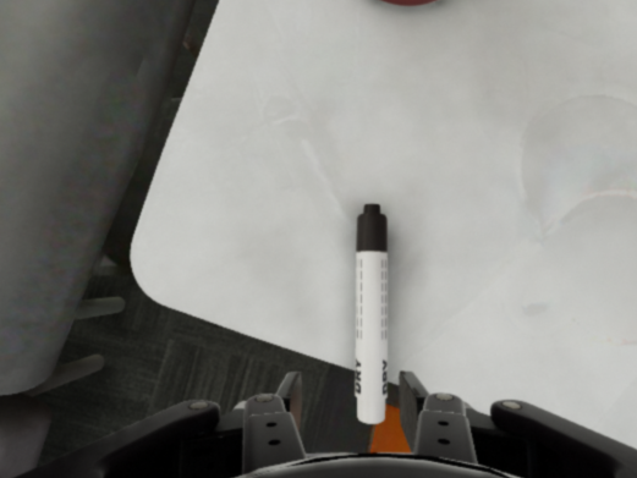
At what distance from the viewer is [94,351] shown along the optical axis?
86.1 cm

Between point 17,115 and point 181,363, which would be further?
point 181,363

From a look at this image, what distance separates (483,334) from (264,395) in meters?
0.142

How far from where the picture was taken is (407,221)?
205mm

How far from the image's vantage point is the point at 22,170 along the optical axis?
1.452 feet

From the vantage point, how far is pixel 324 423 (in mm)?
805

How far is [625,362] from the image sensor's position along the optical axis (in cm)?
18.7

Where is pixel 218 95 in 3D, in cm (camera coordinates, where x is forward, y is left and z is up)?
(22.2, 6.3, 9.2)

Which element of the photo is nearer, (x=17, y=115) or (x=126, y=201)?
(x=17, y=115)

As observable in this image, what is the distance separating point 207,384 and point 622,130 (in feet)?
2.882

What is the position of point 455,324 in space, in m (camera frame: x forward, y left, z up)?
(0.196, -0.082, -0.050)

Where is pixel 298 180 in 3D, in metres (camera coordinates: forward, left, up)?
(0.212, 0.011, 0.037)

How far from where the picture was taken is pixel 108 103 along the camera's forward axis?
0.460 m

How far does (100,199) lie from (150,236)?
0.335 meters

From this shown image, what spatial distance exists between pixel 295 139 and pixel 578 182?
0.591ft

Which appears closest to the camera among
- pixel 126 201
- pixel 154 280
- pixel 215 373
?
pixel 154 280

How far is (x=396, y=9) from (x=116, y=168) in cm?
42.5

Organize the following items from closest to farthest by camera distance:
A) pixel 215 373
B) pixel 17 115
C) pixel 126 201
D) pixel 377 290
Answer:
1. pixel 377 290
2. pixel 17 115
3. pixel 215 373
4. pixel 126 201

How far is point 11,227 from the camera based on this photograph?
0.446 metres

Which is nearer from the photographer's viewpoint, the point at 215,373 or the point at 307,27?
the point at 307,27

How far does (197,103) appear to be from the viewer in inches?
8.74

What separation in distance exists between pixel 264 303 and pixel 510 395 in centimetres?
15.2

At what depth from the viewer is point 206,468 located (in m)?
0.097
